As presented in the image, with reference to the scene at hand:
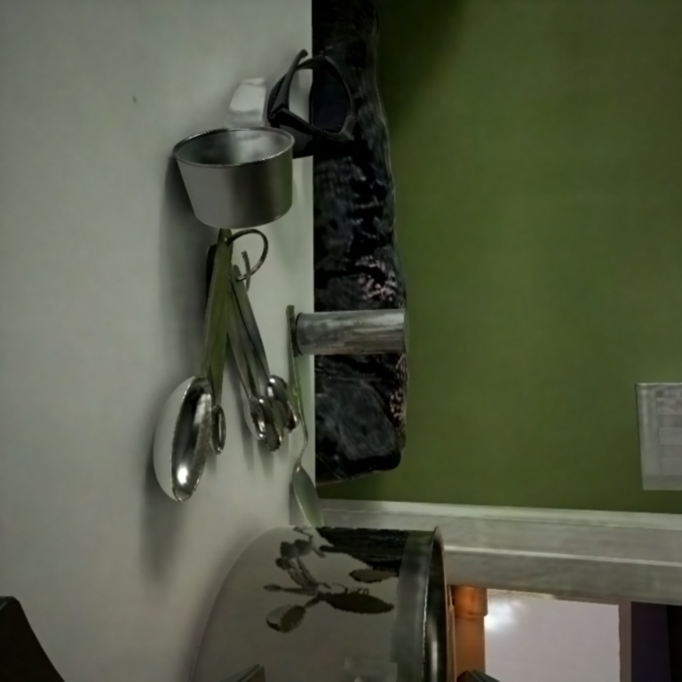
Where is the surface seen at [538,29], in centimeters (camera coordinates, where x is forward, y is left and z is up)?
(99.2, -36.7, 57.7)

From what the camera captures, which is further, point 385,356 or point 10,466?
point 385,356

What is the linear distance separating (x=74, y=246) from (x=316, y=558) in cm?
18.1

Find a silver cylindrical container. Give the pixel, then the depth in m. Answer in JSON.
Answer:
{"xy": [360, 329], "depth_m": 0.378}

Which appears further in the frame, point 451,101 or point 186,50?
point 451,101

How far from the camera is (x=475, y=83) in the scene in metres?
1.009

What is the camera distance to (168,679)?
0.741 feet

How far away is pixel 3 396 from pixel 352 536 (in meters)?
0.189

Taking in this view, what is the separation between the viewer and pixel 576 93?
0.966 meters

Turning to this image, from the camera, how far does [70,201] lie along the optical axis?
0.585 feet

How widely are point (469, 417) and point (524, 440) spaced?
3.95 inches

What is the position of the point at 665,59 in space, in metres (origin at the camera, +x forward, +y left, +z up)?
(0.936, -0.569, 0.492)

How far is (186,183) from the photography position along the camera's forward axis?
23.6cm

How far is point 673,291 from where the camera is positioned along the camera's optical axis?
90.2 centimetres

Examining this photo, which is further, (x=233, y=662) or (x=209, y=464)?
(x=209, y=464)

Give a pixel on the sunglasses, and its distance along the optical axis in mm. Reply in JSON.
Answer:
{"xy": [323, 112], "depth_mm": 436}

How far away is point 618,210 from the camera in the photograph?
0.932 m

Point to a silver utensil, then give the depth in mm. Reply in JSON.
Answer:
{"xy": [302, 477], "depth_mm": 390}

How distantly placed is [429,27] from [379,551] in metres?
1.065

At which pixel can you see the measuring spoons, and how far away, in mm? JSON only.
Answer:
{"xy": [178, 445], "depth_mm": 231}

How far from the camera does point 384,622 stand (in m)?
0.228
